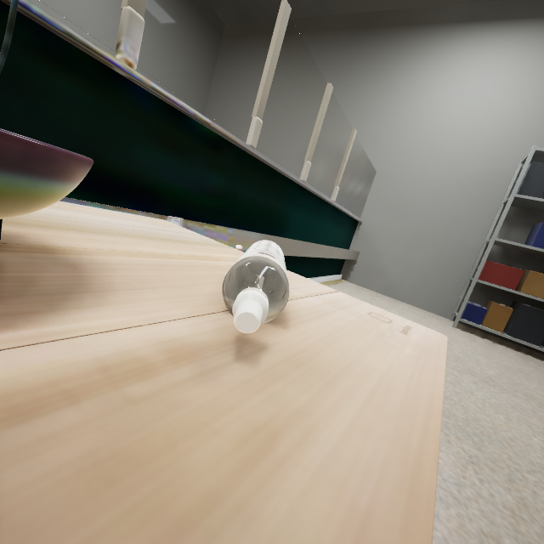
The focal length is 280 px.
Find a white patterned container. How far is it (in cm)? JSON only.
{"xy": [266, 278], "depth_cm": 17.9}
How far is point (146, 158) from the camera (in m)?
0.984
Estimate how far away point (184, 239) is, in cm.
47.8
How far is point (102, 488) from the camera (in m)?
0.072
